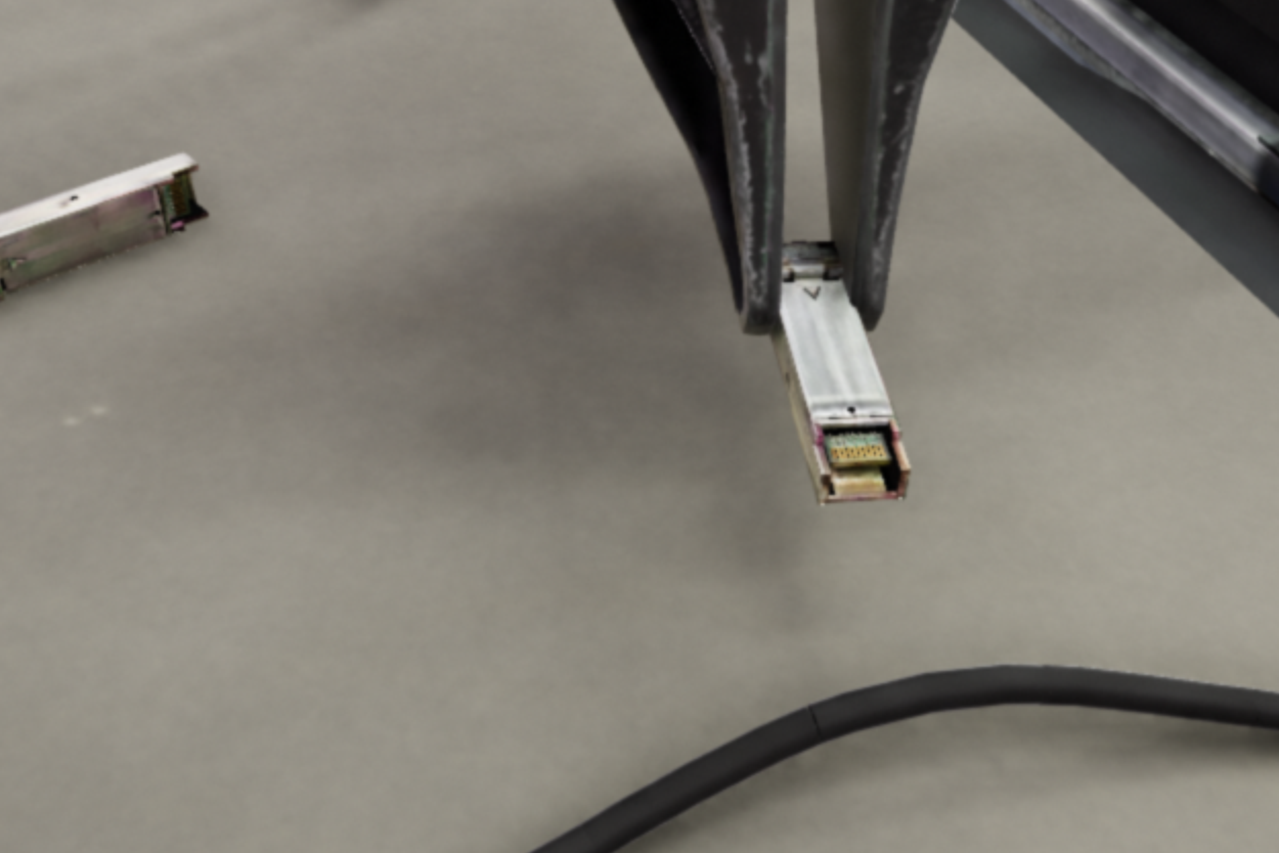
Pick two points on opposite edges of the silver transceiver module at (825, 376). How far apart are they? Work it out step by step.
True size ≈ 1.5 cm
Edge pixels: (785, 388), (876, 362)
Size in pixels = √((876 - 785)² + (388 - 362)²) = 95 px
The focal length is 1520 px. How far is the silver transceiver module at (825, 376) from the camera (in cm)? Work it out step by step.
Distance = focal length × true size / size in pixels = 1520 × 1.5 / 95 = 24.0 cm
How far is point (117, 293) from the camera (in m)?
0.316
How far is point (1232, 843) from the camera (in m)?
0.226
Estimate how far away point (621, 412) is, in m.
0.294
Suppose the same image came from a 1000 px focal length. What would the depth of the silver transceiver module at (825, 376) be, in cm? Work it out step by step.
Distance = focal length × true size / size in pixels = 1000 × 1.5 / 95 = 15.8 cm
